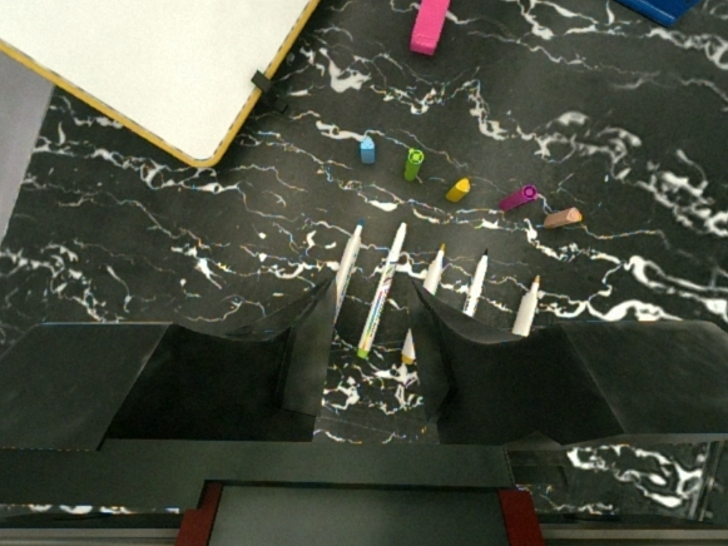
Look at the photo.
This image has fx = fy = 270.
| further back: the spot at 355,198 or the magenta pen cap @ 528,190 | The spot at 355,198. |
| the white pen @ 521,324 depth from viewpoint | 9.5 inches. |
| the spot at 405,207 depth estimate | 10.0 inches. |
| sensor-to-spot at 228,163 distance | 10.3 inches. |
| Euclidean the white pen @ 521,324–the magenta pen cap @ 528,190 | 4.6 inches. |
